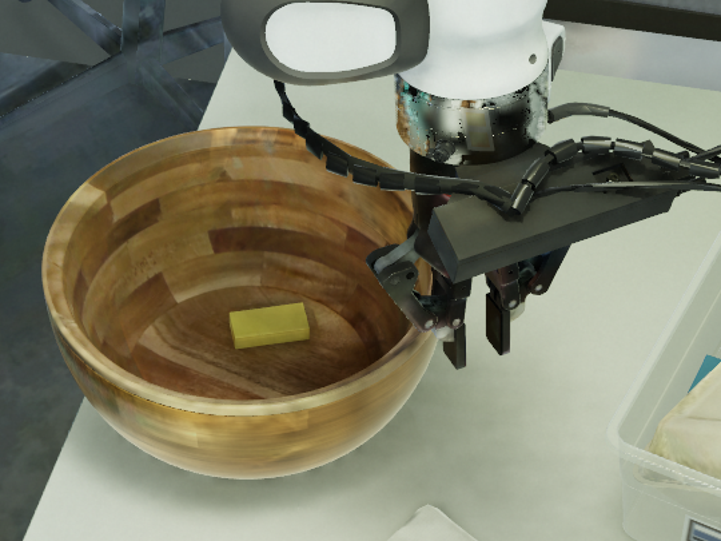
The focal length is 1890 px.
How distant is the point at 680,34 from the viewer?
1799 mm

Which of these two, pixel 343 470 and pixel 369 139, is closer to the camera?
pixel 343 470

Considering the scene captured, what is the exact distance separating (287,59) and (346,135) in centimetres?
71.0

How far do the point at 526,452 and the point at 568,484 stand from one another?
4.3 centimetres

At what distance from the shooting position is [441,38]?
40.17 inches

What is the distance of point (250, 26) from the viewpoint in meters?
1.008

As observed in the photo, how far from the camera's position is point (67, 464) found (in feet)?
4.720

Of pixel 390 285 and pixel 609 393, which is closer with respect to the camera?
pixel 390 285

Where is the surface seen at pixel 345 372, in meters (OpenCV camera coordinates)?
(-0.012, 0.080, 1.486)

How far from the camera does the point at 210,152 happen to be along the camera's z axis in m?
1.495

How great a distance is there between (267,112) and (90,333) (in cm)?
38.0

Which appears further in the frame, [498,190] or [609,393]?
[609,393]

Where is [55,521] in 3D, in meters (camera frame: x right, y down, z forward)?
(-0.226, 0.186, 1.399)

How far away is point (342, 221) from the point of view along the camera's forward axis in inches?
59.48

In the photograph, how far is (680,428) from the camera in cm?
134.1

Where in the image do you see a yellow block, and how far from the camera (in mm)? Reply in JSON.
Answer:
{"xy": [291, 315], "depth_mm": 1511}

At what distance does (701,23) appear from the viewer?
1.786 m

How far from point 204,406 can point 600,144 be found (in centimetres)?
37.2
